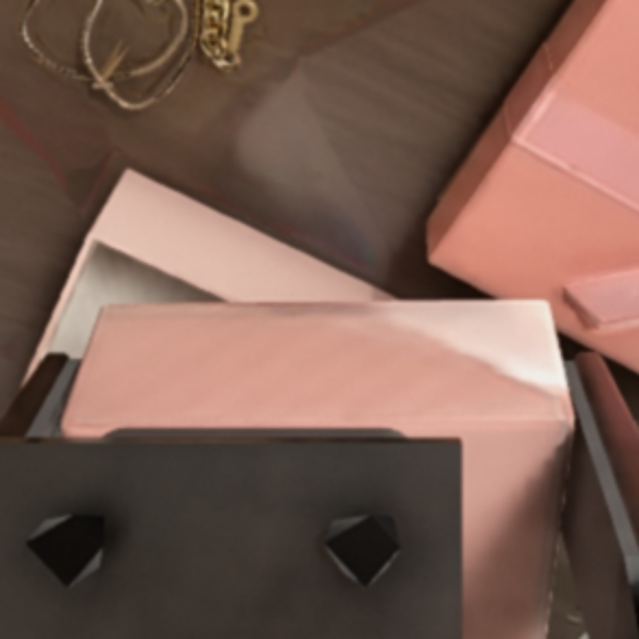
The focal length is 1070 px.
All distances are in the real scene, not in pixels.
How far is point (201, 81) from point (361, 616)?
172 millimetres

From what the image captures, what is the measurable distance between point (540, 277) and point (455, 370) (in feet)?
0.17

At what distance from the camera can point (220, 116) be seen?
22.0 centimetres

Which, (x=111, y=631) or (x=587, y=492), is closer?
(x=111, y=631)

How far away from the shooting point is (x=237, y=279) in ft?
0.70

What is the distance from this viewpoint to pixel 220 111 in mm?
220

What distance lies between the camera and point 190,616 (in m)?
0.06

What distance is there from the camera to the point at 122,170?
0.23m

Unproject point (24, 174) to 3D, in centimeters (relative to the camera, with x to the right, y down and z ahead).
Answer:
(-6.3, -3.1, 23.2)

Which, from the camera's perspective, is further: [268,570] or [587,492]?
[587,492]

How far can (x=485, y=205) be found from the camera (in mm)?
197

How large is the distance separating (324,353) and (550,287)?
0.202 ft

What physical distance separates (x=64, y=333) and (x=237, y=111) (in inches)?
2.60

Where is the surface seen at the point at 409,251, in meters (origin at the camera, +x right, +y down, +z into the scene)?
(0.020, -0.015, 0.233)

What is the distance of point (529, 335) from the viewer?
166 millimetres

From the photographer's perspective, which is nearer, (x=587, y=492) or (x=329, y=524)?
(x=329, y=524)

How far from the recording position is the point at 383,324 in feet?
0.56
